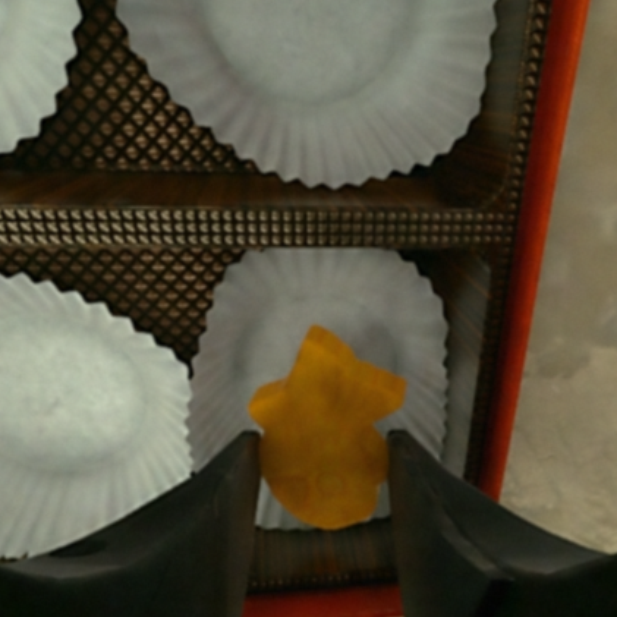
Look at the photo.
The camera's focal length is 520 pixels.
As for the white paper cup located at <305, 63> and the surface at <521, 100>, the farther away is the white paper cup located at <305, 63>.
Along the camera's viewing axis, the orange fish cookie located at <321, 450> is 12.9 centimeters out.
Along the camera's viewing axis, the orange box located at <563, 25> is 9.9 centimeters out.
The camera sees the surface at <116, 364> at a depth of 17.0 centimeters.
